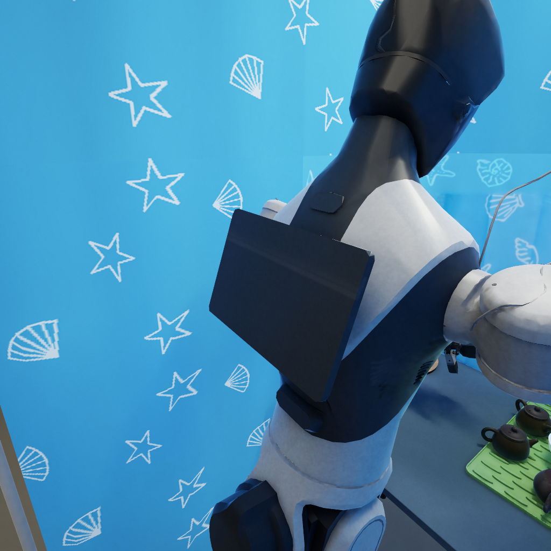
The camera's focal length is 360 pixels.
Is the distance from the camera to the spot at pixel column 359, row 466 smaller than the distance from the camera to the dark teapot at column 502, row 445?
Options: No | Yes
=> Yes
Relative to the camera, is the spot at pixel column 526, row 442 nearer than the spot at pixel column 486, row 323?
Options: No | Yes
=> No
closest to cam between the spot at pixel column 251, row 511 and the spot at pixel column 459, row 22?
Options: the spot at pixel column 251, row 511 | the spot at pixel column 459, row 22
=> the spot at pixel column 459, row 22
Give me the direct distance from the dark teapot at column 502, row 445 to the spot at pixel column 359, row 466.
Options: 24.8 centimeters | 49.5 centimeters
=> 49.5 centimeters
Find the depth of the spot at pixel column 355, row 215.
Options: 30.0 centimeters | 44.9 centimeters
=> 44.9 centimeters
What distance separates the spot at pixel column 296, row 253 from the camera?
Options: 26.7 centimeters | 44.0 centimeters
=> 44.0 centimeters
Report the point-to-point distance between the spot at pixel column 486, row 323 and the spot at pixel column 296, row 253.
Options: 22.2 centimeters | 94.7 centimeters | 45.9 centimeters | 195.5 centimeters
=> 22.2 centimeters
Could you work out the distance between the spot at pixel column 459, row 22 and the spot at pixel column 526, row 442?
Options: 20.9 centimeters | 86.7 centimeters | 176.2 centimeters | 42.6 centimeters
=> 86.7 centimeters
